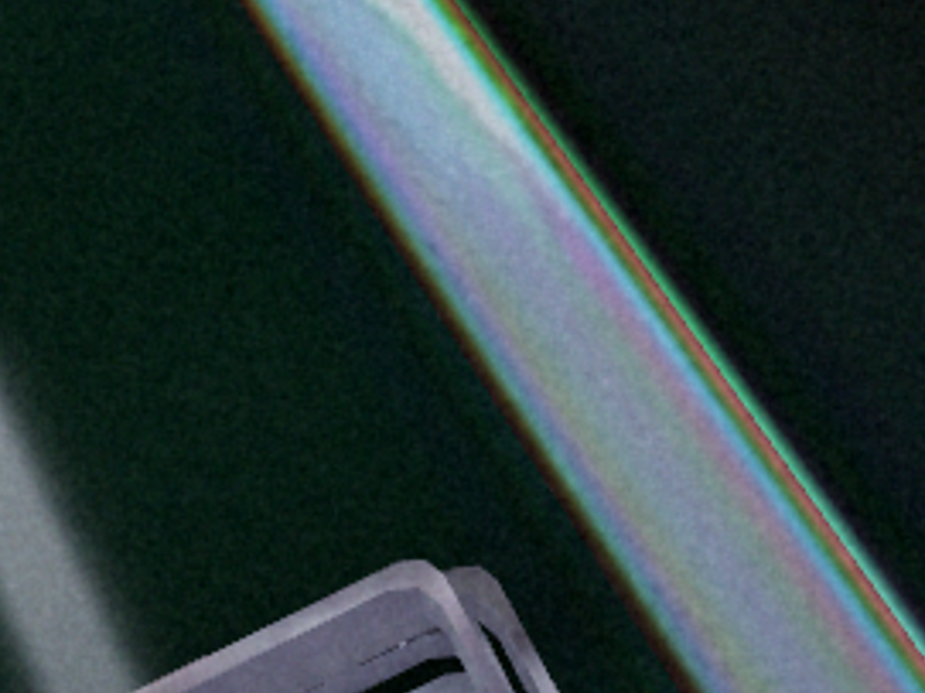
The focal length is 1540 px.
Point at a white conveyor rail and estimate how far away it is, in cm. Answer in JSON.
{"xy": [732, 575], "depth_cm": 26.8}
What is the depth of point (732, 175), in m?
0.315
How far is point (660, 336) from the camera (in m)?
0.291
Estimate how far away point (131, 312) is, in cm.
28.3
